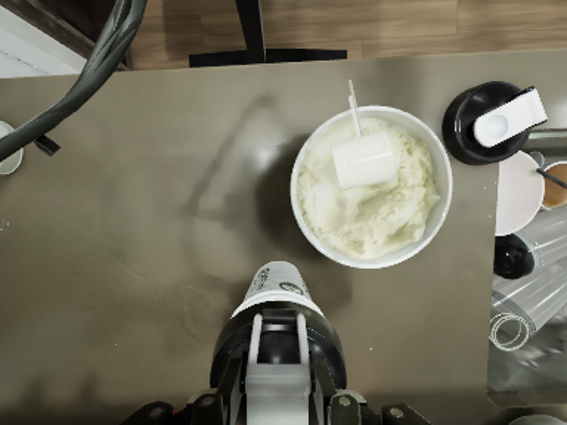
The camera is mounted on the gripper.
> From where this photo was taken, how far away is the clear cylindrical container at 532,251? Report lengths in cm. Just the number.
42.2
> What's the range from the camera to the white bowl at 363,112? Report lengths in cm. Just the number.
23.9
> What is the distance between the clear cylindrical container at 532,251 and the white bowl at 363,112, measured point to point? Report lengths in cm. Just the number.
43.2
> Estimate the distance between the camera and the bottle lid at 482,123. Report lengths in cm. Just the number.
25.7
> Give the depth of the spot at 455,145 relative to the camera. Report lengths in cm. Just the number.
29.2
